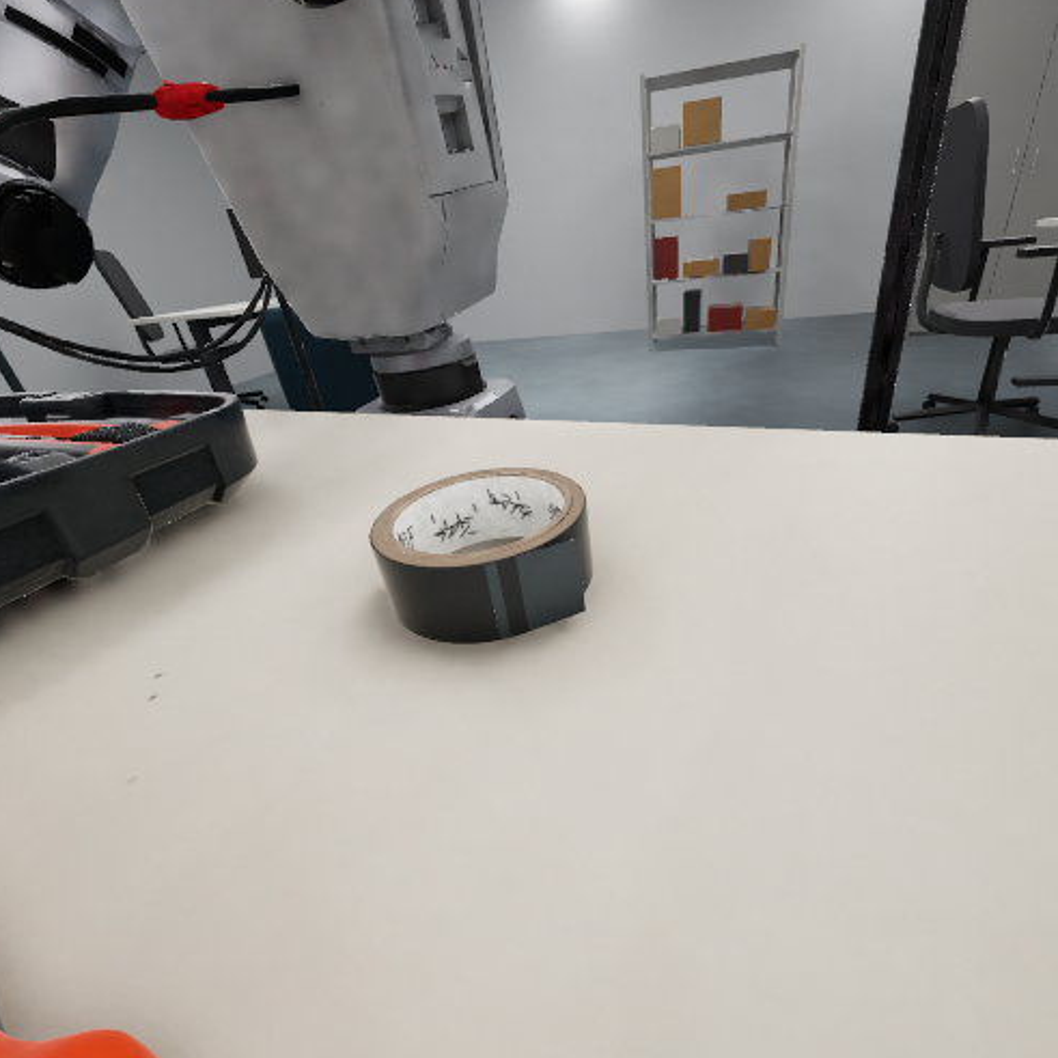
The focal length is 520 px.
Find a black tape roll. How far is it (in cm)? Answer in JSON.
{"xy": [444, 509], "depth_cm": 12.9}
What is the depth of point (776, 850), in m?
0.06
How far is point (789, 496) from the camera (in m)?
0.14
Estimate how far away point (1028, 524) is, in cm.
11.9
